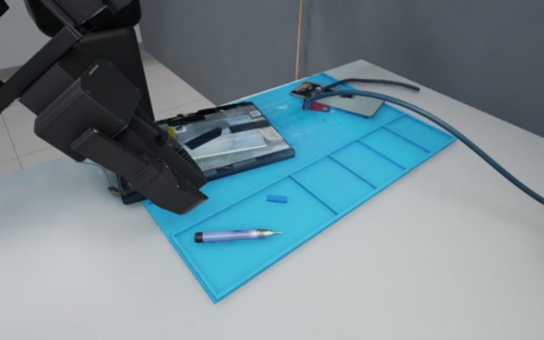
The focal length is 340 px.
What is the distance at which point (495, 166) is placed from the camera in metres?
0.372

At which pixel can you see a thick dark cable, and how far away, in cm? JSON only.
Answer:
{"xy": [508, 177], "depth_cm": 37.4}

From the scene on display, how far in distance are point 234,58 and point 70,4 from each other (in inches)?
64.12

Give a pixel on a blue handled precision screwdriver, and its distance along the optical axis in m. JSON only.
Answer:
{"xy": [240, 235], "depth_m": 0.367}

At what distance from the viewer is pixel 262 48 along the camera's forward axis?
5.158ft

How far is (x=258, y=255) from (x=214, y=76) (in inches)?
72.35

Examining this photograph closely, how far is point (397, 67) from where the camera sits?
1.064 meters

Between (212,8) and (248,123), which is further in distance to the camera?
(212,8)

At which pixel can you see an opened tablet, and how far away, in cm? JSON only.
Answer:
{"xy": [275, 145], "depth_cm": 49.6}

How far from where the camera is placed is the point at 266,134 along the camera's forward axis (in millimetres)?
514

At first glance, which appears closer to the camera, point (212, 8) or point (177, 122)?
point (177, 122)

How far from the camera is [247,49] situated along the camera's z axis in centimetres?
166.6

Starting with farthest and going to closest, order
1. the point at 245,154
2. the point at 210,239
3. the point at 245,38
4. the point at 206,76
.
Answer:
1. the point at 206,76
2. the point at 245,38
3. the point at 245,154
4. the point at 210,239

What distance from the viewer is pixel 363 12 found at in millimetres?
1083

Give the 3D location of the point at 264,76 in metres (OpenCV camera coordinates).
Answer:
(-0.035, -0.450, 1.641)

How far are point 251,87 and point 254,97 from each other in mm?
1193

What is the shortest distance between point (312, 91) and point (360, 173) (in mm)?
217

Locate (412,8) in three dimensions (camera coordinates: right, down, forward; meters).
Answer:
(0.396, -0.454, 0.956)

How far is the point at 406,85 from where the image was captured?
26.24 inches

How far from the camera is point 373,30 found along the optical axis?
107.9cm
